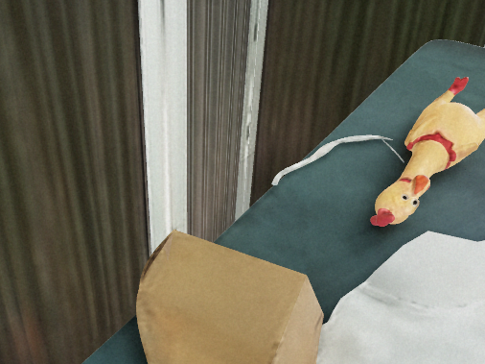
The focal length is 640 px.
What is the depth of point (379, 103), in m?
0.893
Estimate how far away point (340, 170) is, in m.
0.755
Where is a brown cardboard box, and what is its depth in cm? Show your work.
Location: (267, 316)
Endpoints: (136, 305), (316, 360)
Size in the image = sqrt((316 - 136)^2 + (360 - 305)^2) = 188 px
Real size ≈ 15.2 cm
Depth = focal length * real size / size in the image = 640 * 15.2 / 188 = 51.7 cm
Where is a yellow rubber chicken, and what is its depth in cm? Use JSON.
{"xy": [436, 138], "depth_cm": 72.8}
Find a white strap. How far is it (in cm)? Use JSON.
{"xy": [293, 167], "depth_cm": 74.6}
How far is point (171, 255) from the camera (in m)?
0.541
